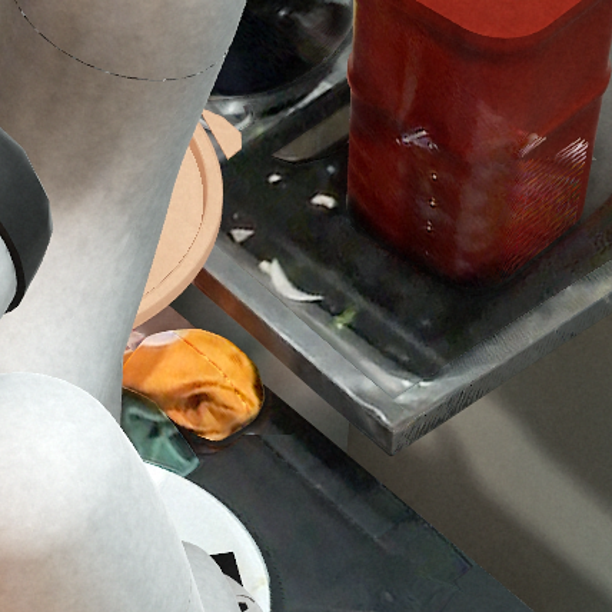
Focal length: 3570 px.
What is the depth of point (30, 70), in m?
1.654
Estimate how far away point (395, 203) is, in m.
2.397
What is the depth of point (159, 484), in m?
2.392
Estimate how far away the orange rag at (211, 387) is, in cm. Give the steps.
Physical size ≈ 9.6 cm
Edges: (143, 341), (255, 417)
Size in pixels = √((255 - 143)² + (417 - 341)²) = 135 px
Depth = focal length · physical size / size in pixels = 3570 · 9.6 / 135 = 253.9 cm
